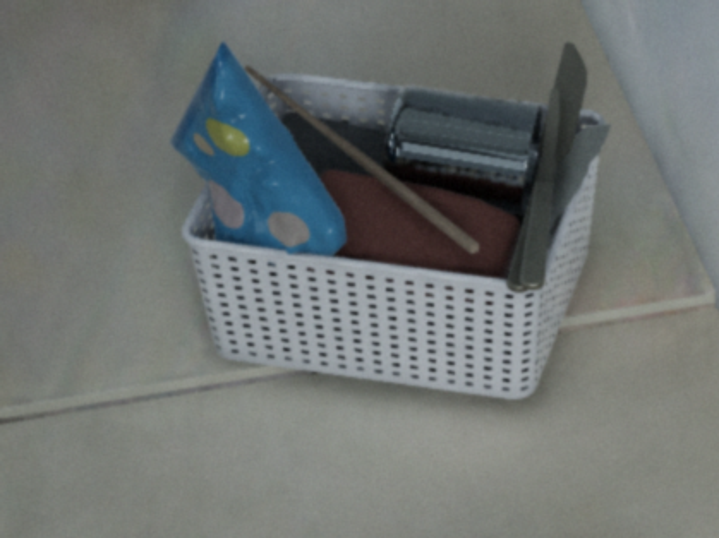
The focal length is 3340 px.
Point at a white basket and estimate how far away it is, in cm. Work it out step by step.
Position in the image: (227, 249)
Edges: (204, 302), (578, 276)
Apparent size = √((578 - 204)² + (302 - 276)²) = 375 px
True size ≈ 21.4 cm
Distance from the camera = focal length · true size / apparent size = 3340 · 21.4 / 375 = 190.6 cm
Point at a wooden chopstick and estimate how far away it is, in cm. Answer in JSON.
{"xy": [429, 213], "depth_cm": 183.6}
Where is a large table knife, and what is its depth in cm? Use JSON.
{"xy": [573, 84], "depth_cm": 195.7}
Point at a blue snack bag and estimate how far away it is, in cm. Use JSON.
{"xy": [270, 191], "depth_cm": 183.0}
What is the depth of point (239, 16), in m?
2.193
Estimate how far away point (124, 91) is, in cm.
212.5
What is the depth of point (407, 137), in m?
1.871
